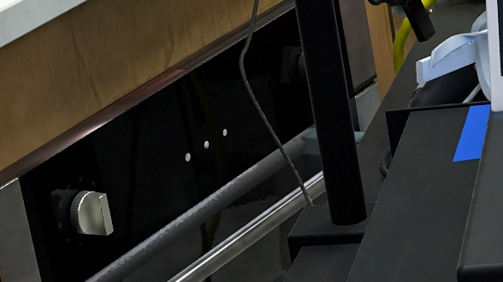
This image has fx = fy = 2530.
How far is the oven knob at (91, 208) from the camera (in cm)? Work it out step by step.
Actual size ≈ 3.7 cm
Opposite edges: (91, 191), (91, 233)
Apparent size = 233 − 191 = 42 px
Distance = focal length × actual size / apparent size = 2530 × 3.7 / 42 = 222.9 cm
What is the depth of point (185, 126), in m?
2.31
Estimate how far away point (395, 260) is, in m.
1.61
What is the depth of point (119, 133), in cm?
223.4
